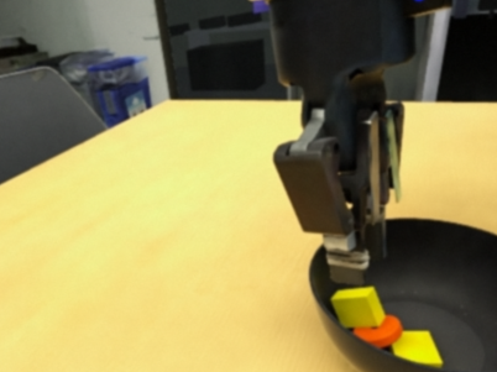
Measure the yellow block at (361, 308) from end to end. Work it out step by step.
True span ~ 3.5 cm
Edges: (335, 311), (380, 306)
Span in pixels = sqrt((380 - 335)**2 + (311 - 306)**2) = 45 px
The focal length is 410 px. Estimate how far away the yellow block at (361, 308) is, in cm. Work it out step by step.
Distance from the camera = focal length * true span / span in pixels = 410 * 3.5 / 45 = 31.9 cm
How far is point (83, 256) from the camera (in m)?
0.49
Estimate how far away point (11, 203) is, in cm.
64.5
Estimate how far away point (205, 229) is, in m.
0.51
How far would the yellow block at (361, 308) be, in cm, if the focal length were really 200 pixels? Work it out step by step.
Distance from the camera = focal length * true span / span in pixels = 200 * 3.5 / 45 = 15.6 cm
